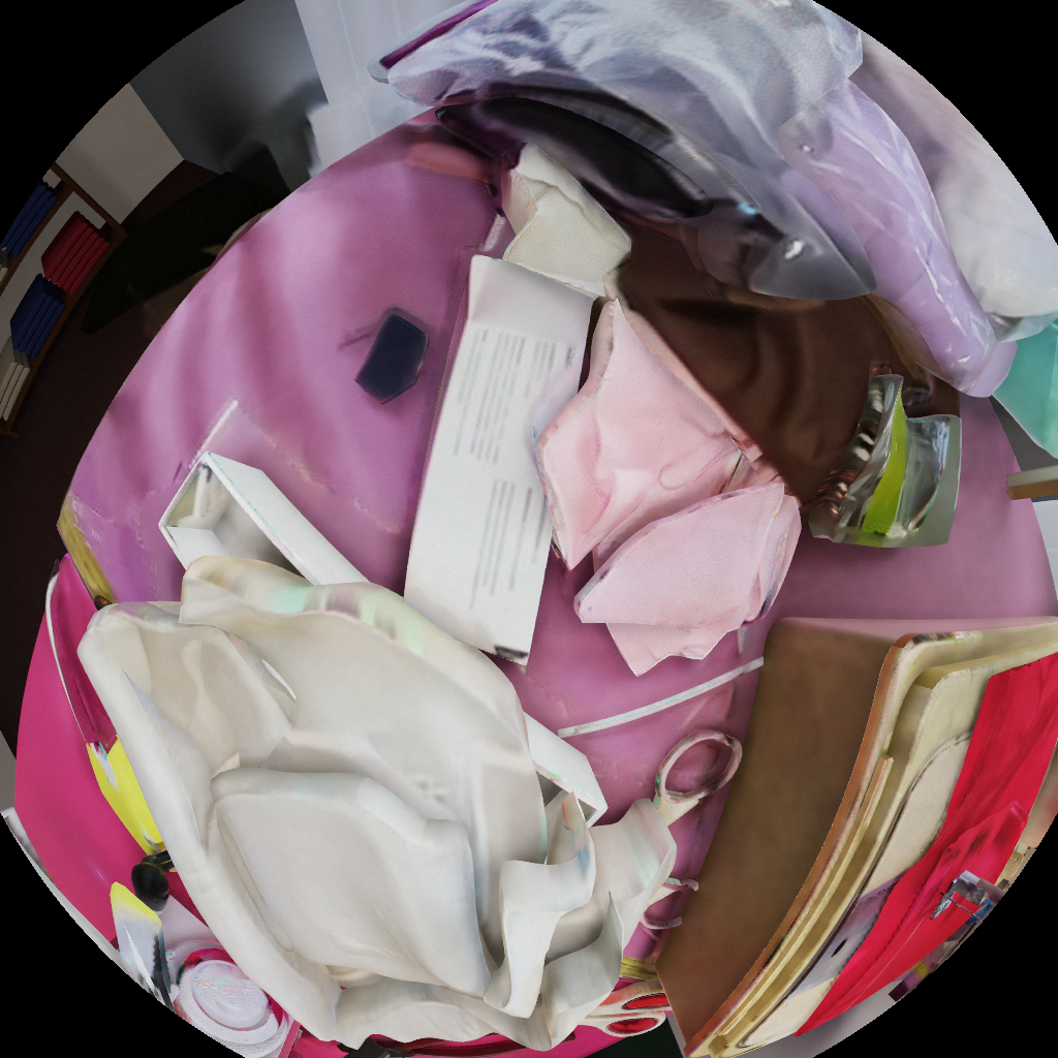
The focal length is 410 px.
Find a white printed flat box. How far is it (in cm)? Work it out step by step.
Location: (493, 490)
Edges: (426, 446), (538, 466)
Apparent span = √((538 - 426)² + (466 - 446)²) = 114 px
Actual span ≈ 3.6 cm
Distance from the camera = focal length · actual span / apparent span = 410 · 3.6 / 114 = 12.9 cm
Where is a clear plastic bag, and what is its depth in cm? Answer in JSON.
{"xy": [727, 127], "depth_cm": 6.1}
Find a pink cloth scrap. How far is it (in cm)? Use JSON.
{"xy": [619, 440], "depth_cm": 11.4}
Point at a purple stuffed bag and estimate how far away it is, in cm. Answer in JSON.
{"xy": [951, 351], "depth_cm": 8.5}
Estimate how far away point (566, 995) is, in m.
0.06
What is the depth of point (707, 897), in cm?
12.9
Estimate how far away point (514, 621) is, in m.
0.13
